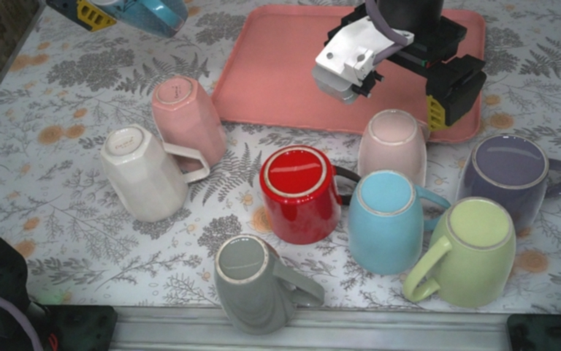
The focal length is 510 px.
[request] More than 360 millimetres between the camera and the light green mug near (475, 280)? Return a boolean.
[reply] True
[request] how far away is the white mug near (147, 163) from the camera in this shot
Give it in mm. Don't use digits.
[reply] Five hundred eighty-four millimetres.
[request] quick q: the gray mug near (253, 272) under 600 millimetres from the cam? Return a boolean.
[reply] True
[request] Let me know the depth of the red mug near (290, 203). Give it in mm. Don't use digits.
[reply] Five hundred thirty-seven millimetres.
